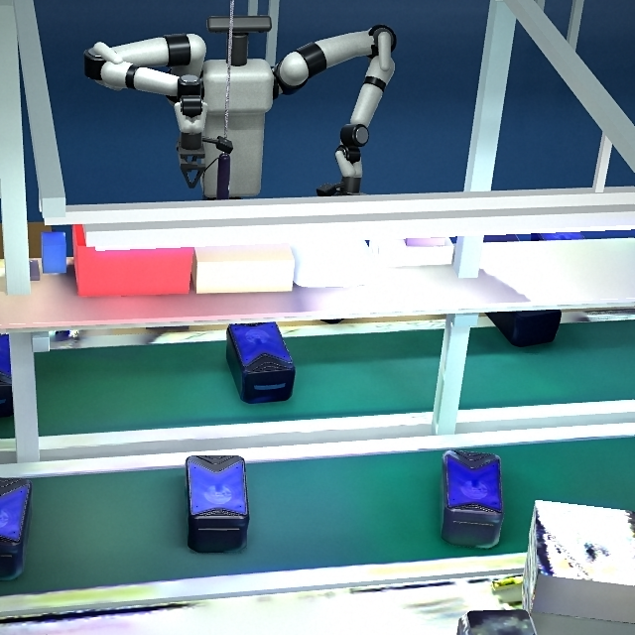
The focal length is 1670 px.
Operator: nearer the camera? the hanging dark purple cylinder at (x=221, y=179) or the spot at (x=274, y=557)
Answer in a sentence.
Robot: In the depth comparison of the hanging dark purple cylinder at (x=221, y=179) and the spot at (x=274, y=557), the closer one is the spot at (x=274, y=557).
Operator: Say the depth of the spot at (x=133, y=61). Answer in a sentence.
Robot: From where the picture was taken, the spot at (x=133, y=61) is about 4.52m away.
Operator: Is the spot at (x=257, y=478) nearer to the camera than the spot at (x=364, y=106), or the other way round? Answer in a sentence.
Robot: Measured from the camera, the closer of the spot at (x=364, y=106) and the spot at (x=257, y=478) is the spot at (x=257, y=478).
Operator: Tell me how far it is between the spot at (x=165, y=413) and the hanging dark purple cylinder at (x=221, y=179). Answer in a sentence.
Robot: The direct distance between the spot at (x=165, y=413) and the hanging dark purple cylinder at (x=221, y=179) works out to 0.69m.
Operator: What distance is there between the spot at (x=257, y=478) and the spot at (x=364, y=106)? Answer in a sentence.
Robot: A straight line from the spot at (x=257, y=478) to the spot at (x=364, y=106) would be 1.21m long.
Operator: what is distance of the spot at (x=181, y=68) to the camera
Answer in a sentence.
Robot: From where the picture was taken, the spot at (x=181, y=68) is about 4.61m away.
Operator: Checking: how far is the spot at (x=133, y=61) from the spot at (x=274, y=557)? Answer in a sentence.
Robot: Going straight from the spot at (x=133, y=61) to the spot at (x=274, y=557) covers 1.50m.
Operator: dist the spot at (x=181, y=68) to the spot at (x=300, y=460)? Answer in a sentence.
Robot: The direct distance between the spot at (x=181, y=68) and the spot at (x=300, y=460) works out to 1.21m.
